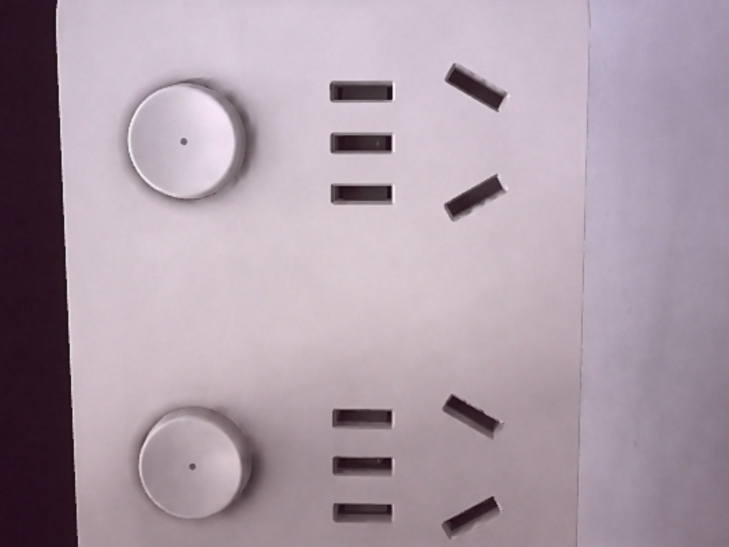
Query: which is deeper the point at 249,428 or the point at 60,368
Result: the point at 60,368
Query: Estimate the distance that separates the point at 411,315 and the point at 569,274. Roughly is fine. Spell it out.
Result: two centimetres
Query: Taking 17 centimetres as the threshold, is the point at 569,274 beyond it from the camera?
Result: no
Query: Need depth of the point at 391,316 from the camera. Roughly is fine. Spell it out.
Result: thirteen centimetres
